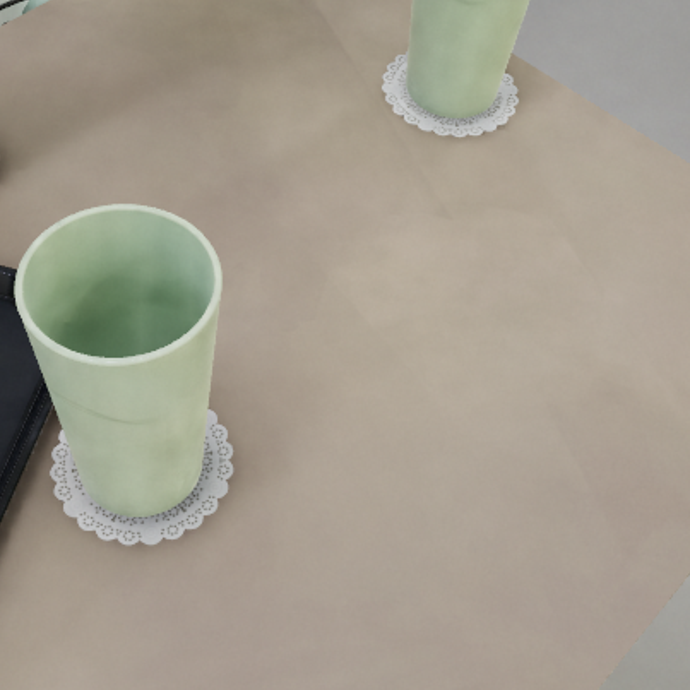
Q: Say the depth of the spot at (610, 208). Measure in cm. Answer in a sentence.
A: From where the picture was taken, the spot at (610, 208) is about 75.6 cm away.
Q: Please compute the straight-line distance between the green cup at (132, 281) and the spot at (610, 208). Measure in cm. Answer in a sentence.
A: The spot at (610, 208) lies at a distance from the green cup at (132, 281) of about 36.0 cm.
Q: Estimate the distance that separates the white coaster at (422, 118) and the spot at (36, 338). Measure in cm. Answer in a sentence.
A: From the white coaster at (422, 118) to the spot at (36, 338) it is 40.7 cm.
